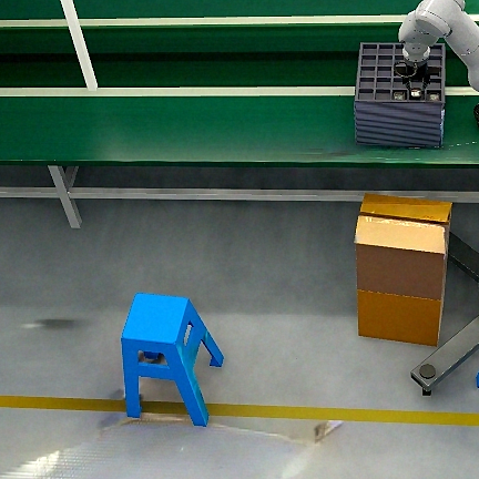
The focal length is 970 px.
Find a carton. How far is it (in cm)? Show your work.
Position in the image: (420, 324)
Edge pixels: (357, 302), (442, 310)
Apparent span = √((442 − 357)² + (310 − 302)²) = 85 px
Real span ≈ 30.8 cm
Distance = focal length × real span / apparent span = 970 × 30.8 / 85 = 351.5 cm
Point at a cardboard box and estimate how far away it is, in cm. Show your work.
Position in the image: (407, 230)
Edge pixels: (395, 294), (406, 197)
Apparent span = √((406 − 395)² + (294 − 197)²) = 98 px
Real span ≈ 35.6 cm
Distance = focal length × real span / apparent span = 970 × 35.6 / 98 = 352.4 cm
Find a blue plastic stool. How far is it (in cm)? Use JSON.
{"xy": [152, 313], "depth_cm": 328.7}
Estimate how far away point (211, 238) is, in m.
4.069
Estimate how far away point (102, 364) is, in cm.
371.2
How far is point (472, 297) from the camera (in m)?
3.762
